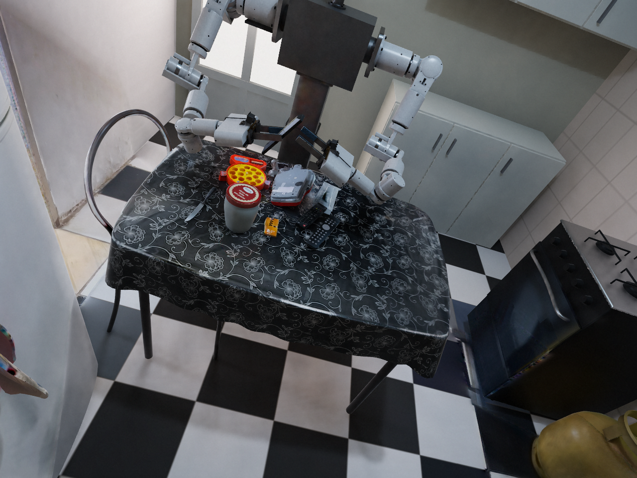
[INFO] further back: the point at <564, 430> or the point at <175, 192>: The point at <564, 430>.
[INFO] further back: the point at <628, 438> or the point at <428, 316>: The point at <628, 438>.
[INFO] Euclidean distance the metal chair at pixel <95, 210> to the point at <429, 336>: 1.07 metres.
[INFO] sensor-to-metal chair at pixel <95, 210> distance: 1.07 metres.
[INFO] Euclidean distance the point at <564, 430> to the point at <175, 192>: 1.86 metres.
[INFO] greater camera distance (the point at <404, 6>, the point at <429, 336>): The point at <404, 6>.
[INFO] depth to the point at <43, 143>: 1.56 metres.
